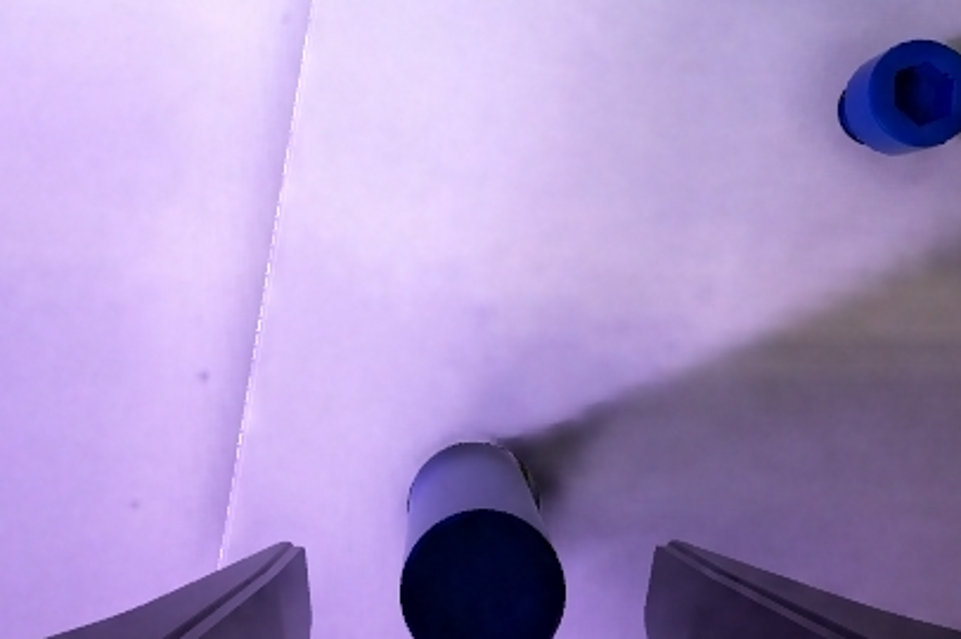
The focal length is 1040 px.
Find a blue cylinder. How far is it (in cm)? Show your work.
Pixel: (486, 519)
Edges: (402, 559), (558, 559)
Apparent size = 558 - 402 = 156 px
Physical size ≈ 1.5 cm
Depth = focal length * physical size / apparent size = 1040 * 1.5 / 156 = 10.0 cm
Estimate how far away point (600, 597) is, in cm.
13.4
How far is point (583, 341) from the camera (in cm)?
13.5
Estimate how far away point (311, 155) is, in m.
0.14
